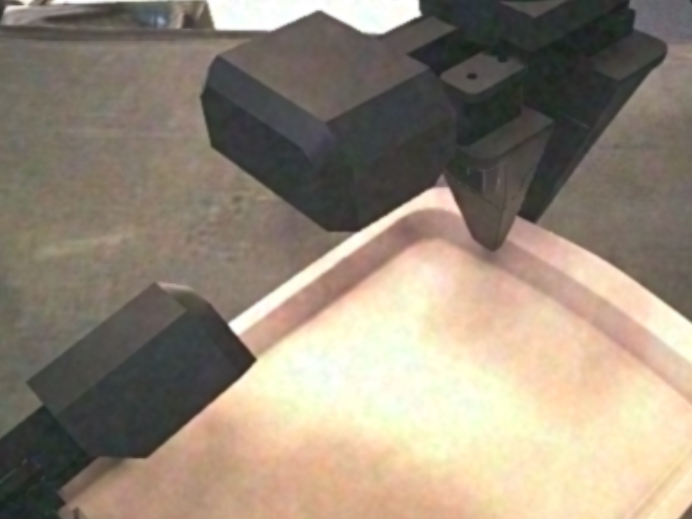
Question: Give the 3D distance separating the point at [386, 79] and the point at [125, 464]. Use inches. Roughly is fine. Say it as you would aloud.
Answer: Six inches.

Question: How much is the distance from the point at [161, 120] to the point at [204, 195]? Use inches. Roughly is fine. Say it as you would aloud.
Answer: Four inches.

Question: How far is the point at [125, 464] from me, looking through this camera? Use inches. Roughly is fine. Say it as you would aloud.
Answer: Eleven inches.

Question: Is the point at [484, 222] less than 7 inches out from the lens? True or false?
Answer: False.

Question: Which is the closer of the two, the point at [354, 202] or the point at [161, 120]?
Answer: The point at [354, 202].

